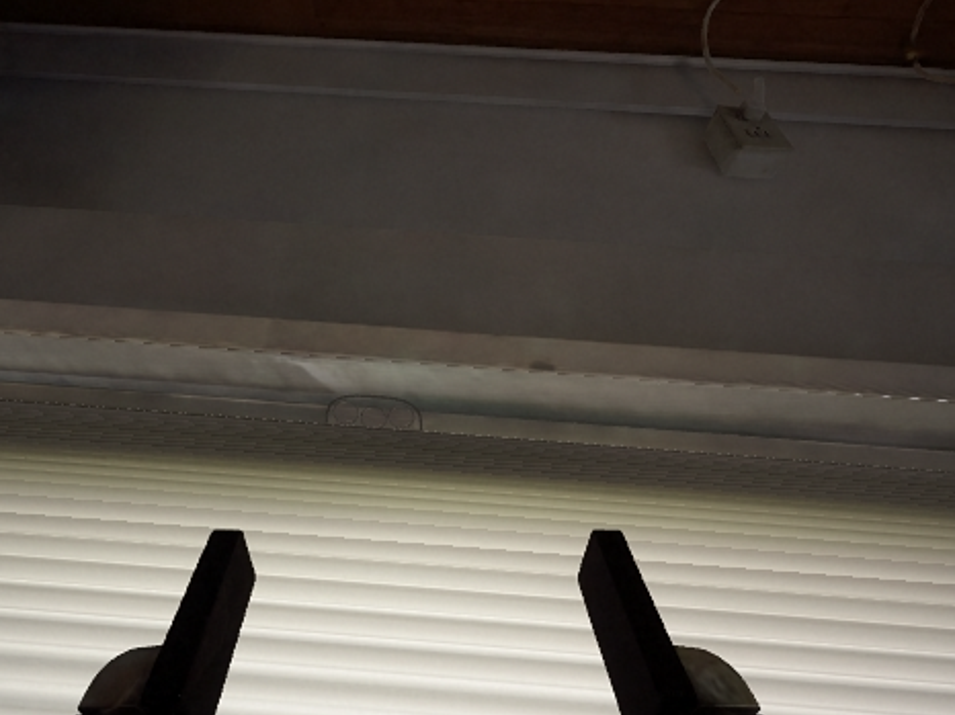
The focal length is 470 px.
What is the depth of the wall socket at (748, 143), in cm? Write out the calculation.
Actual span ≈ 7.6 cm
Endpoints: (744, 178), (751, 121)
Apparent span = √((751 − 744)² + (178 − 121)²) = 57 px
Distance = focal length × actual span / apparent span = 470 × 7.6 / 57 = 62.7 cm
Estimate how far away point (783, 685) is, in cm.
19.5
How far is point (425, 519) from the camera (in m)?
0.243
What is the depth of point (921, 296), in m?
0.354
